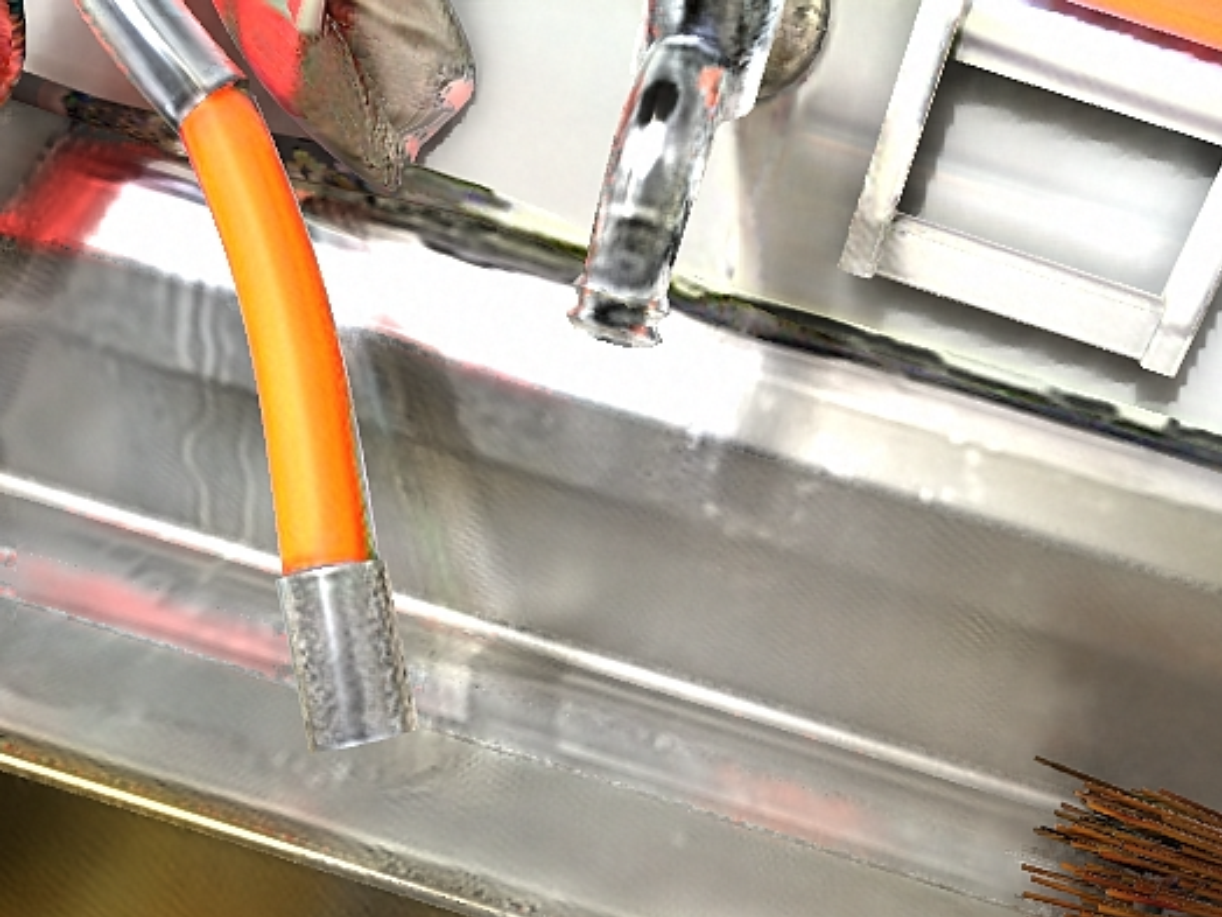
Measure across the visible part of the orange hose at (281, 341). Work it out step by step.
True size ≈ 15.3 cm
Edges: (228, 86), (366, 741)
Apparent size = √((366 - 228)² + (741 - 86)²) = 669 px
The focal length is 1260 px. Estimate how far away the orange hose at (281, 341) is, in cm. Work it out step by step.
Depth = focal length · true size / apparent size = 1260 · 15.3 / 669 = 28.8 cm
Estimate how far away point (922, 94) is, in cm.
31.4
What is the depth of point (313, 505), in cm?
28.2
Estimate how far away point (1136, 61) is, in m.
0.308
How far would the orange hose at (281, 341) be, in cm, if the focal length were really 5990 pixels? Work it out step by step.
Depth = focal length · true size / apparent size = 5990 · 15.3 / 669 = 137.0 cm
